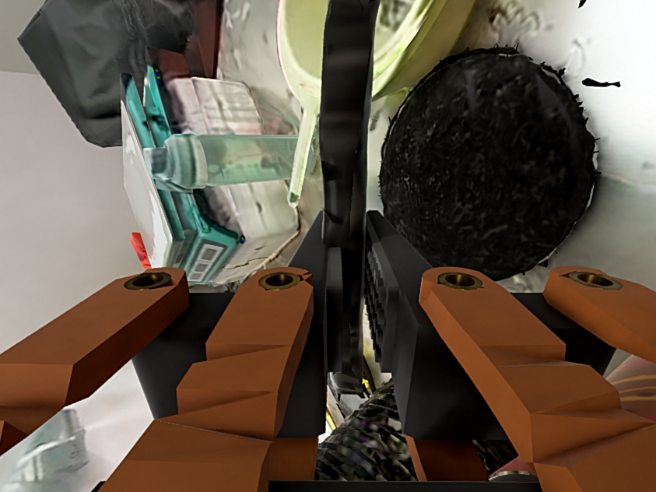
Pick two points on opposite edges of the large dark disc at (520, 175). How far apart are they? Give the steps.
Physical size: about 20.0 cm
Edge pixels: (392, 127), (590, 202)
Apparent size = sqrt((590 - 392)^2 + (202 - 127)^2) = 212 px
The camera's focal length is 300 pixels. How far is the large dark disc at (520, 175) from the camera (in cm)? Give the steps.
Depth = focal length * physical size / apparent size = 300 * 20.0 / 212 = 28.3 cm
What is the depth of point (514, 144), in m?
0.245
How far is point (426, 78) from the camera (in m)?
0.289
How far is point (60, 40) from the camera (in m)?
0.520
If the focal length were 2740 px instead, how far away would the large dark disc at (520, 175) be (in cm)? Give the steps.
Depth = focal length * physical size / apparent size = 2740 * 20.0 / 212 = 258.5 cm
